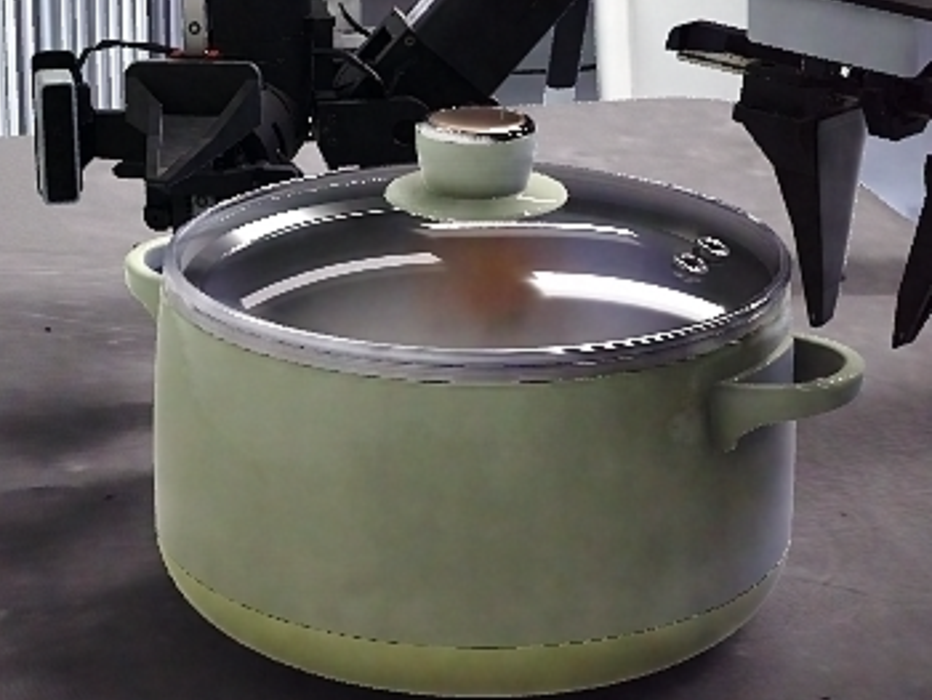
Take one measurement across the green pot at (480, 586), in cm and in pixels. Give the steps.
Real size ≈ 23.8 cm
Edge pixels: (154, 453), (793, 505)
Size in the image = √((793 - 154)² + (505 - 453)²) = 641 px
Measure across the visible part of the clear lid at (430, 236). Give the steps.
Real size ≈ 23.2 cm
Edge pixels: (173, 236), (776, 236)
Size in the image = 776 - 173 = 603 px
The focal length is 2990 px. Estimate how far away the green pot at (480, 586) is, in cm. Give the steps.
Depth = focal length · real size / size in the image = 2990 · 23.8 / 641 = 111.0 cm
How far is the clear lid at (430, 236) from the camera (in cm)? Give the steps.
Depth = focal length · real size / size in the image = 2990 · 23.2 / 603 = 115.0 cm
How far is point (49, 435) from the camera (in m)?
1.362
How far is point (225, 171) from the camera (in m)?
1.336
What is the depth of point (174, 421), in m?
1.116
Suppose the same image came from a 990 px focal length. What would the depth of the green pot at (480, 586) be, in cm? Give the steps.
Depth = focal length · real size / size in the image = 990 · 23.8 / 641 = 36.8 cm
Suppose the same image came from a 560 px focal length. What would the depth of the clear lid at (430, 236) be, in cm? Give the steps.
Depth = focal length · real size / size in the image = 560 · 23.2 / 603 = 21.5 cm
